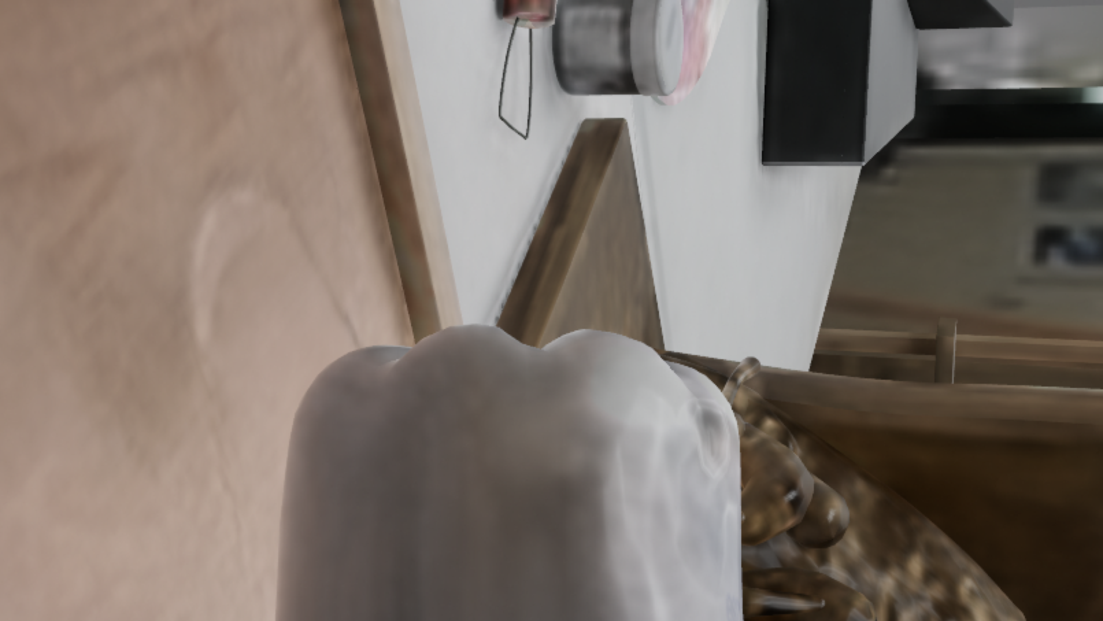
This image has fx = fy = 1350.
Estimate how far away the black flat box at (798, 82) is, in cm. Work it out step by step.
True span ≈ 7.2 cm
Edges: (764, 81), (845, 84)
Apparent span = √((845 − 764)² + (84 − 81)²) = 81 px
Distance from the camera = focal length × true span / apparent span = 1350 × 7.2 / 81 = 120.0 cm
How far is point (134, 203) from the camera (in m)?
0.37
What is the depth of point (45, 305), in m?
0.34
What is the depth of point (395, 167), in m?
0.50
